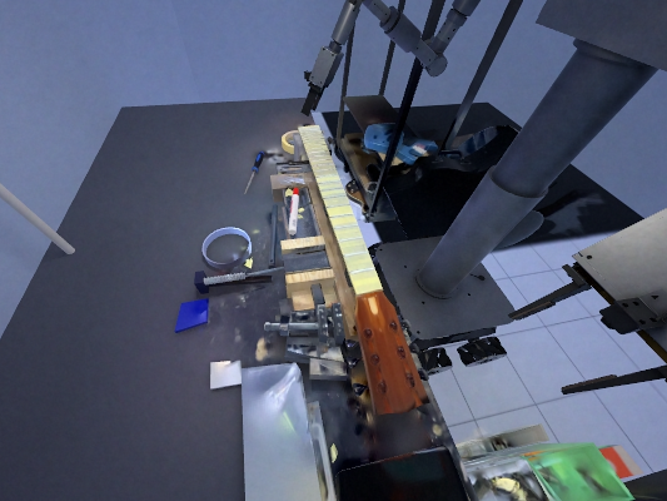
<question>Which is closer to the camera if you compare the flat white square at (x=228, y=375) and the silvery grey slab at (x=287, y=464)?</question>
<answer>the silvery grey slab</answer>
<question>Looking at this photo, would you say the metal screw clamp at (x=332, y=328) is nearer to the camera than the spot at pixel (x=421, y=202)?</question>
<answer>yes</answer>
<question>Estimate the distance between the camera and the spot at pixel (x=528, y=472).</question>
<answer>86.6 centimeters</answer>
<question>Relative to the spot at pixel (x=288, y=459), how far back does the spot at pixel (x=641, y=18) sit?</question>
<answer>13.4 centimeters</answer>
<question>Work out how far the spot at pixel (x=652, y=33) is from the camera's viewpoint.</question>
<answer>45.1 centimeters</answer>
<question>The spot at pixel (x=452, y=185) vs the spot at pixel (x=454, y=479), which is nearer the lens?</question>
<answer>the spot at pixel (x=454, y=479)</answer>
